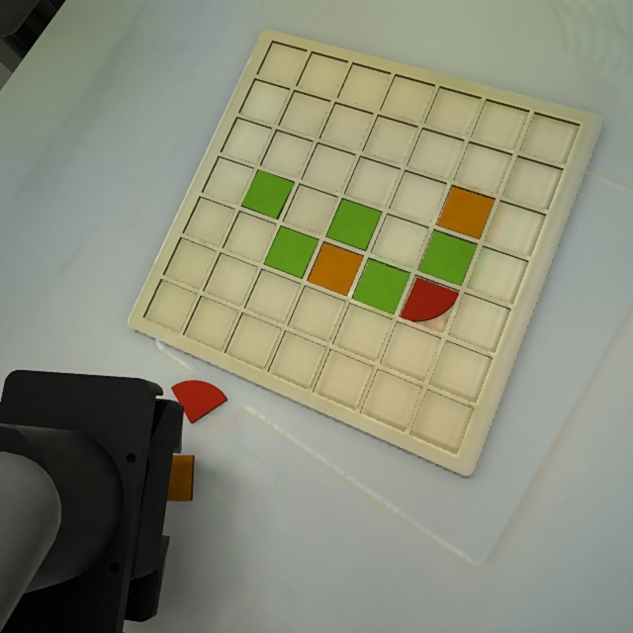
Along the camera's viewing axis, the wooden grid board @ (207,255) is 38.9 cm out.
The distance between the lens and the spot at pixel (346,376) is 35.6 cm.
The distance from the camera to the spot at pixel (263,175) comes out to 39.1 cm.
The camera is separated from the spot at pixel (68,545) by 20.5 cm.
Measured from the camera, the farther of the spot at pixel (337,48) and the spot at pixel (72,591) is the spot at pixel (337,48).
